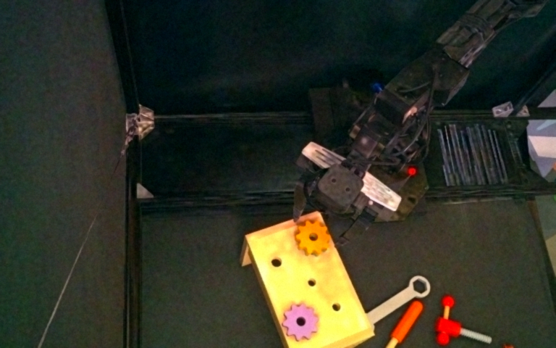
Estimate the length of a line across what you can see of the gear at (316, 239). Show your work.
Physical size: about 5.3 cm
Opposite edges: (298, 227), (327, 247)
Size in the image = sqrt((327 - 298)^2 + (247 - 227)^2) = 35 px
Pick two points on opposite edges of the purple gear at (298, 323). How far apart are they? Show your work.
Physical size: about 5.5 cm
Opposite edges: (287, 335), (314, 308)
Size in the image = sqrt((314 - 287)^2 + (335 - 308)^2) = 38 px
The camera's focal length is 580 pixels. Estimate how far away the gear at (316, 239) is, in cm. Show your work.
Distance = focal length * physical size / size in the image = 580 * 5.3 / 35 = 87.8 cm
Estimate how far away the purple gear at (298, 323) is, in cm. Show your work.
Distance = focal length * physical size / size in the image = 580 * 5.5 / 38 = 83.9 cm
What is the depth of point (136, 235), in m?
0.98
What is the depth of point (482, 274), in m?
1.04
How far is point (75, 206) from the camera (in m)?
0.56
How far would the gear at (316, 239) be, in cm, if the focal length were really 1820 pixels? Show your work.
Distance = focal length * physical size / size in the image = 1820 * 5.3 / 35 = 275.6 cm
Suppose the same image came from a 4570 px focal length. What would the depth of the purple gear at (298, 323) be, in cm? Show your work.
Distance = focal length * physical size / size in the image = 4570 * 5.5 / 38 = 661.4 cm
